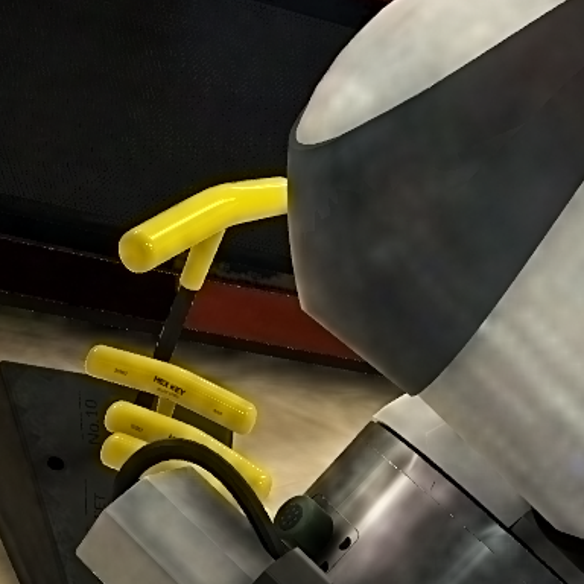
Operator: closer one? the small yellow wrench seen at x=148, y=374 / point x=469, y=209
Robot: Point x=469, y=209.
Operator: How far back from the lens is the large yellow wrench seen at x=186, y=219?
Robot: ~57.9 cm.
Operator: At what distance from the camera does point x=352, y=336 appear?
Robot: ~26.5 cm.
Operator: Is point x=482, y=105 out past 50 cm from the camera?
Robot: No.
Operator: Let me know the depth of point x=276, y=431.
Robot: ~81.5 cm.
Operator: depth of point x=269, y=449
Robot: ~79.6 cm.
